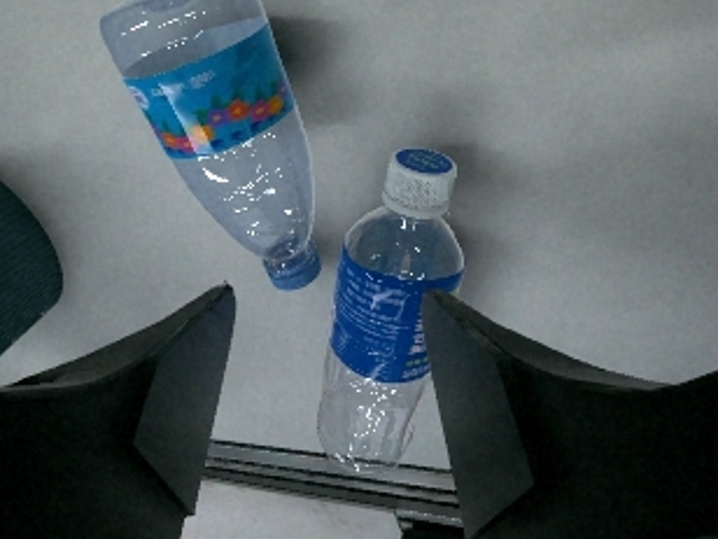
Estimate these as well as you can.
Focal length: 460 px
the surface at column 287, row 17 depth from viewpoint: 0.213 m.
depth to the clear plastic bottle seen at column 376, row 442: 0.284 m.
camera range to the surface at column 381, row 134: 0.235 m.
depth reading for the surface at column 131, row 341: 0.094 m.
